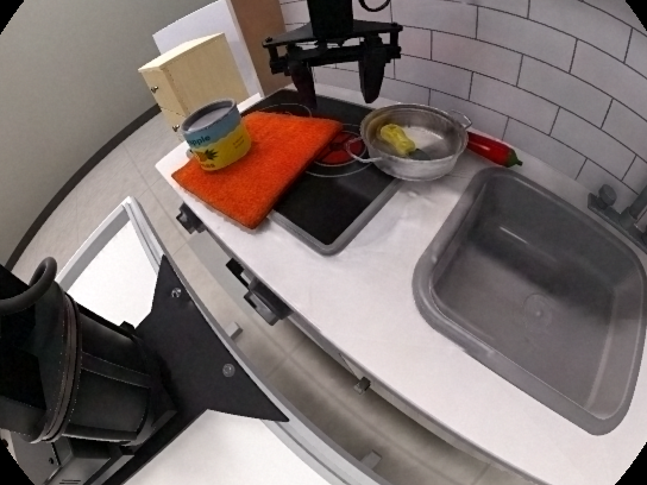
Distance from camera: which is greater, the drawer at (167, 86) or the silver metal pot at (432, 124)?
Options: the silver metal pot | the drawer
the drawer
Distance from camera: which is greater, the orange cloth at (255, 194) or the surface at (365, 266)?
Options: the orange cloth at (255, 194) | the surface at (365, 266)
the orange cloth at (255, 194)
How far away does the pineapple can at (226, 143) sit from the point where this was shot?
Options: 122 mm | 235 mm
235 mm
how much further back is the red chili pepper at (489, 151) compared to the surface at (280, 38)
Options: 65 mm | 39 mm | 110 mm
65 mm
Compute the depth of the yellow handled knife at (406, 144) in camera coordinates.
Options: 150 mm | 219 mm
219 mm
